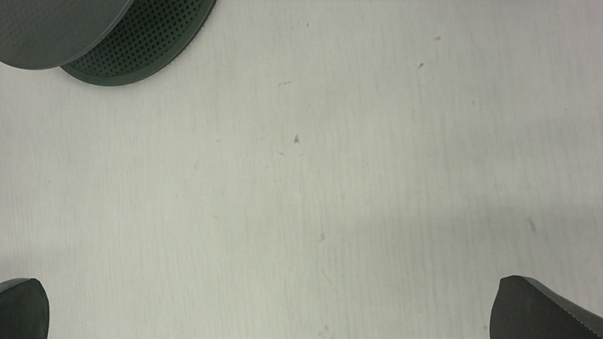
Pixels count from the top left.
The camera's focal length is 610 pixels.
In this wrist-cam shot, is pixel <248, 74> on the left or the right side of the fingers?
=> left
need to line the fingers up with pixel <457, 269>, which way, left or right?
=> right
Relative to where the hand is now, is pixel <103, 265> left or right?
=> left
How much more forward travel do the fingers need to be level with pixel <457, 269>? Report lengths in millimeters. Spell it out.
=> one hundred twenty-one millimetres
